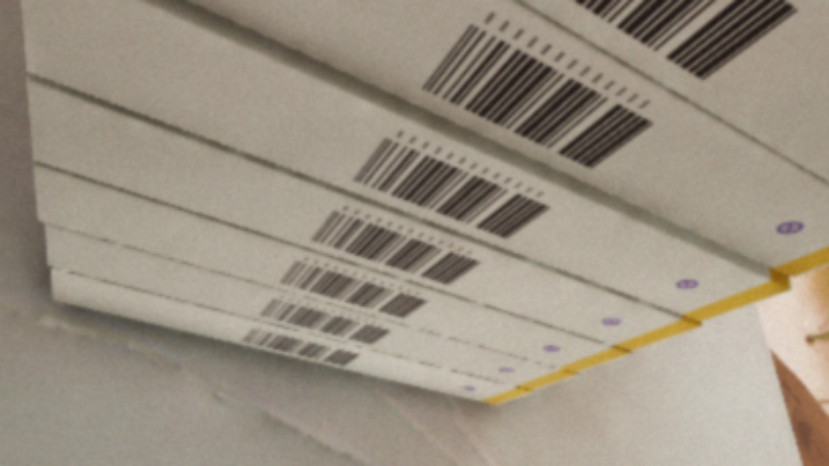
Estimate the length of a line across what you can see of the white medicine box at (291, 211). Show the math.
True size: about 12.5 cm
Edges: (31, 115), (653, 345)
Size in pixels = sqrt((653 - 31)^2 + (345 - 115)^2) = 663 px
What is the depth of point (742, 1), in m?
0.067
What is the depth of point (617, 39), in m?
0.073
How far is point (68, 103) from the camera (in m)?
0.085
